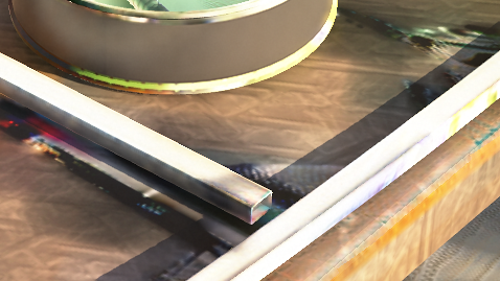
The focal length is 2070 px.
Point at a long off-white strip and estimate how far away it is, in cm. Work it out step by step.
Position in the image: (365, 179)
Edge pixels: (344, 167), (368, 199)
Size in pixels = √((368 − 344)² + (199 − 167)²) = 40 px
Physical size ≈ 1.4 cm
Distance = focal length × physical size ÷ size in pixels = 2070 × 1.4 ÷ 40 = 72.5 cm
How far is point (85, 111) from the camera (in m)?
0.767
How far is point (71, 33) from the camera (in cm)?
78.8
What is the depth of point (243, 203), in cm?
72.5
